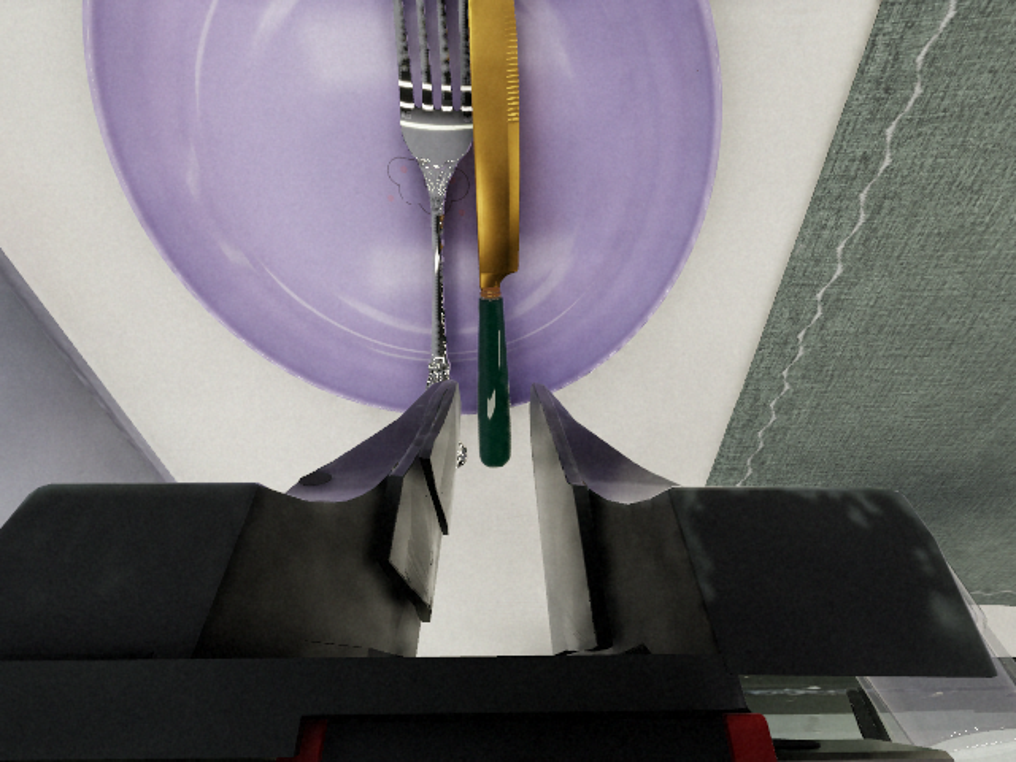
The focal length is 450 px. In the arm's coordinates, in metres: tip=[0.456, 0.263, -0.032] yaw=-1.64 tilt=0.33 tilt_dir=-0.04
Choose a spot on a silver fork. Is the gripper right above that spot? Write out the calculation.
Silver fork: at (440, 142)
Spot straight below the gripper: (494, 321)
Error right in the picture ≈ -0.019 m
Error up in the picture ≈ 0.060 m
Picture right, in the arm's axes = (cos(yaw), sin(yaw)) = (cos(-1.64), sin(-1.64)) = (-0.069, -0.998)
Picture up, in the arm's axes = (-sin(yaw), cos(yaw)) = (0.998, -0.069)
Move = error right × picture right + error up × picture up = -0.019 × (-0.069, -0.998) + 0.060 × (0.998, -0.069) = (0.061, 0.015) m
Target = tip + move = (0.456, 0.263) + (0.061, 0.015) = (0.517, 0.278) m
Distance to move = √(0.061² + 0.015²) = 0.063 m
Lined up (within 0.02 m)? 0.063 ≥ 0.02, so no
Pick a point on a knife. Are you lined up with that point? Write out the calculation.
Knife: at (492, 167)
Spot straight below the gripper: (494, 321)
Error right in the picture ≈ 0.000 m
Error up in the picture ≈ 0.053 m
Picture right, in the arm's axes = (cos(yaw), sin(yaw)) = (cos(-1.64), sin(-1.64)) = (-0.069, -0.998)
Picture up, in the arm's axes = (-sin(yaw), cos(yaw)) = (0.998, -0.069)
Move = error right × picture right + error up × picture up = 0.000 × (-0.069, -0.998) + 0.053 × (0.998, -0.069) = (0.053, -0.004) m
Target = tip + move = (0.456, 0.263) + (0.053, -0.004) = (0.509, 0.259) m
Distance to move = √(0.053² + (-0.004)²) = 0.053 m
Lined up (within 0.02 m)? 0.053 ≥ 0.02, so no
